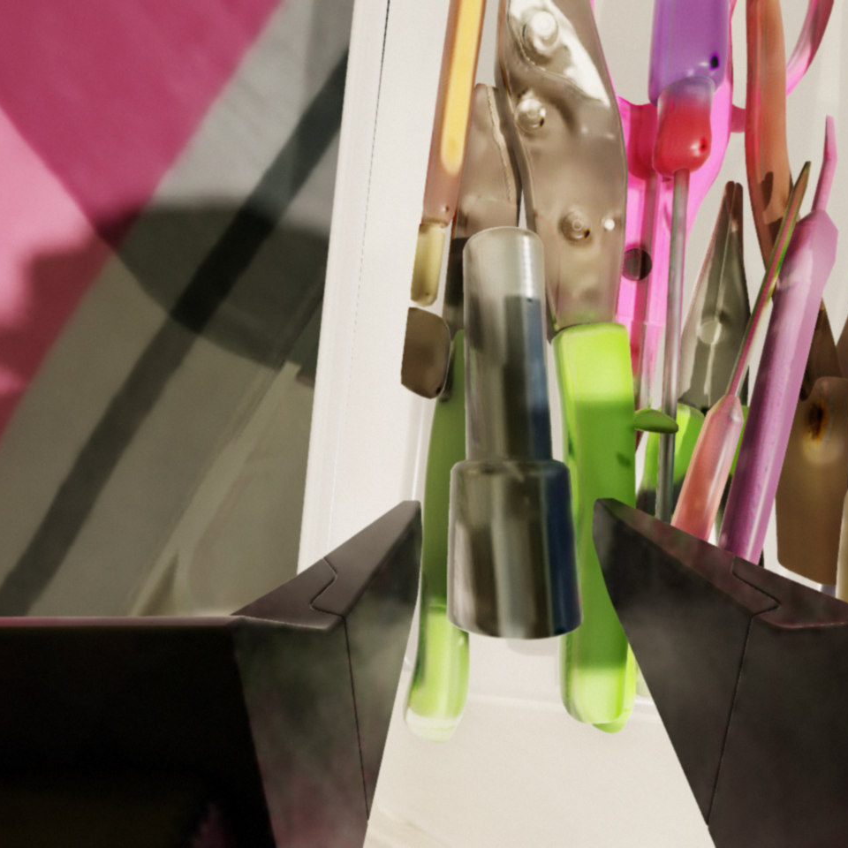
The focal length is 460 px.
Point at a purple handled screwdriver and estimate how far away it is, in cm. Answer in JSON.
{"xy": [693, 55], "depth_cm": 11.8}
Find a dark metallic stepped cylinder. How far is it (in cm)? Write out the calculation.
Position in the image: (495, 550)
Opposite edges: (480, 231), (517, 640)
Span in the image = √((517 − 480)² + (640 − 231)²) = 411 px
True span ≈ 9.4 cm
Depth = focal length × true span ÷ span in the image = 460 × 9.4 ÷ 411 = 10.5 cm
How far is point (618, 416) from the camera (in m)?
0.118
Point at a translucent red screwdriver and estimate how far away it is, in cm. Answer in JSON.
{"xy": [710, 448], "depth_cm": 12.1}
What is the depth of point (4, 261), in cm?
15.2
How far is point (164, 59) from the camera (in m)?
0.151
